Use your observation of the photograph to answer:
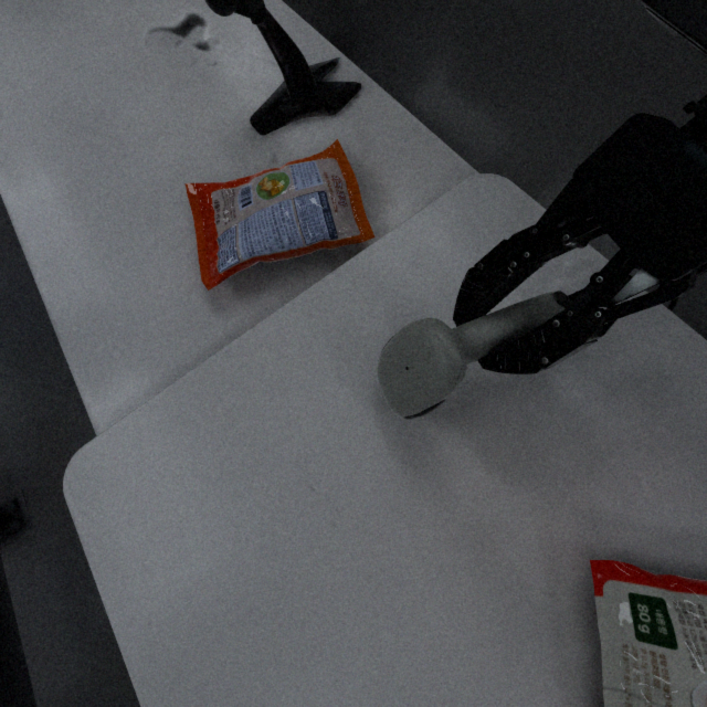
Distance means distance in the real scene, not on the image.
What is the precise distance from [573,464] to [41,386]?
5.405 ft

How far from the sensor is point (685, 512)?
29.6 cm

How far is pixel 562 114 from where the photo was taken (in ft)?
4.522

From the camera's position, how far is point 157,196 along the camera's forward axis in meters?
0.540

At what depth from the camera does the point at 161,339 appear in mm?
461

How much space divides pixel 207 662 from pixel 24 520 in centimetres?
127.2

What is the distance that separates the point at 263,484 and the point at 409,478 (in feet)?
0.461

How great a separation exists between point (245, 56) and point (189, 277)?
43.1 centimetres

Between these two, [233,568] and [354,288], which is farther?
[354,288]

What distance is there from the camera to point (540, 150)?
1338 mm

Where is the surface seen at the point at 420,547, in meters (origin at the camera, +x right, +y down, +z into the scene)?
(0.059, 0.170, 0.313)

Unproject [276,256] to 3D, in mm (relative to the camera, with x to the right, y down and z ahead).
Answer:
(-92, -116, 429)

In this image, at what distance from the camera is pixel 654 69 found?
4.562 ft

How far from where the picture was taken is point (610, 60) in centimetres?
143.3

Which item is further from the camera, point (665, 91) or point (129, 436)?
point (665, 91)

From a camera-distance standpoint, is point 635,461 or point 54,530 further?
point 54,530

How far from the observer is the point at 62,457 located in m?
1.194
